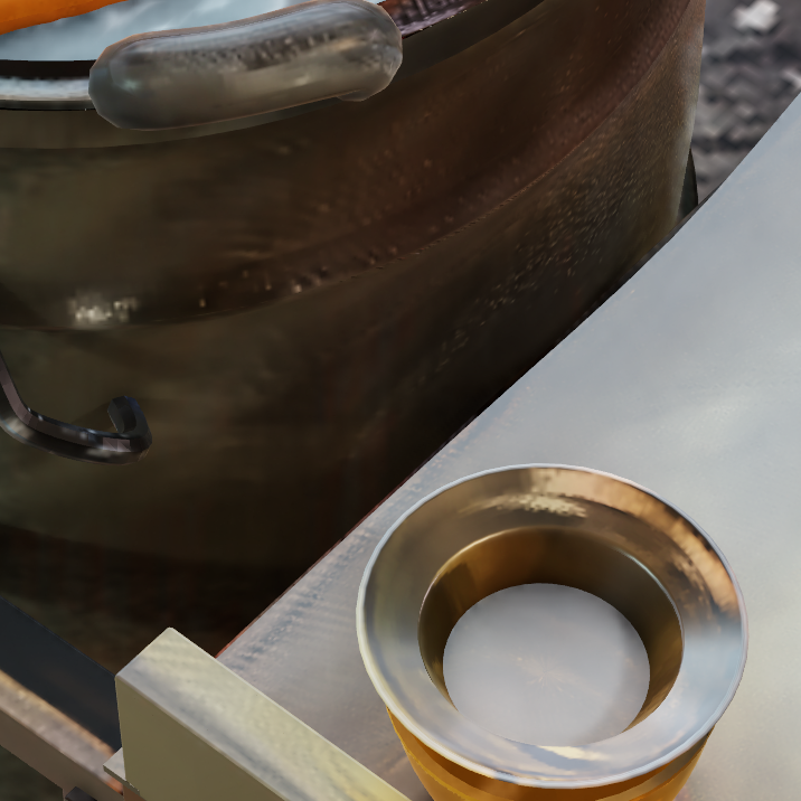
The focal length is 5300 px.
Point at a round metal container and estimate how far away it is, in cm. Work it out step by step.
Position in the image: (483, 576)
Edge pixels: (356, 625), (748, 625)
Span in pixels = 748 - 356 = 392 px
True span ≈ 14.4 cm
Distance = focal length * true span / span in pixels = 5300 * 14.4 / 392 = 194.7 cm
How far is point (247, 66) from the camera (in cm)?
199.7
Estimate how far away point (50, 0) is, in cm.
215.7
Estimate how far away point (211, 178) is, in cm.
217.3
